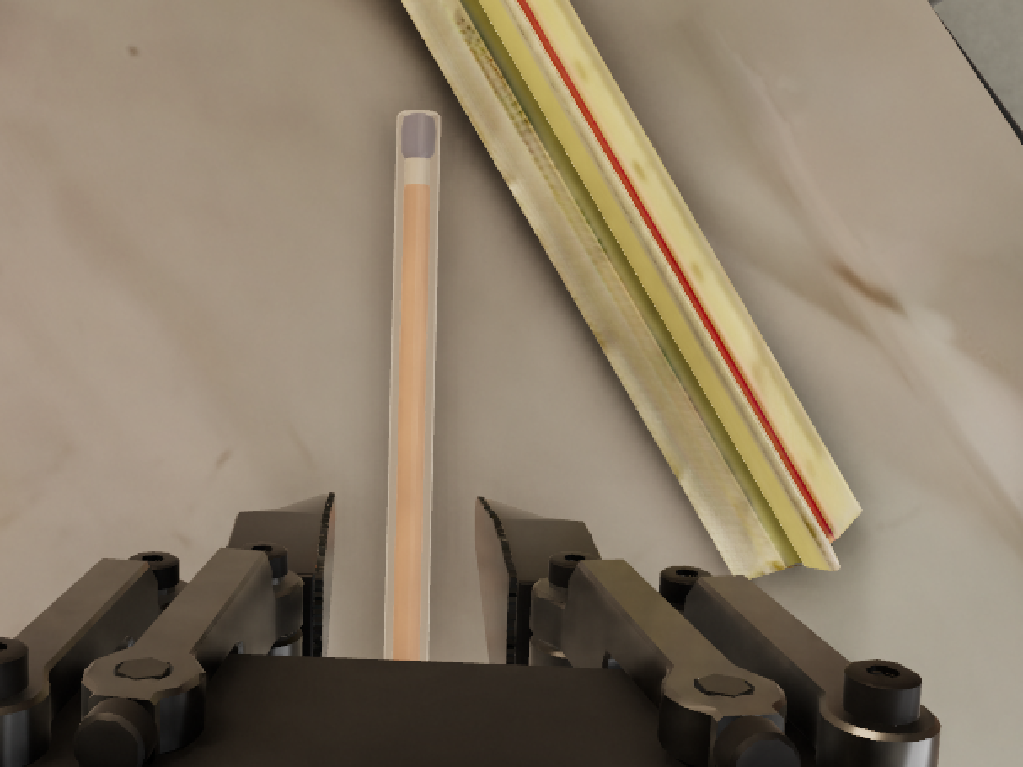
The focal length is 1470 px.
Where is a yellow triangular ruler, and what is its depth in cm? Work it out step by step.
Location: (715, 366)
Opposite edges: (527, 219), (653, 146)
Span in pixels = √((653 - 527)² + (219 - 146)²) = 146 px
Actual span ≈ 2.5 cm
Depth = focal length · actual span / span in pixels = 1470 · 2.5 / 146 = 25.2 cm
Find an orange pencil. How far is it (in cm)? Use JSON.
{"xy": [398, 629], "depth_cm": 25.3}
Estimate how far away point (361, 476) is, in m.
0.263
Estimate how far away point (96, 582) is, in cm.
15.4
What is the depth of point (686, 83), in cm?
26.8
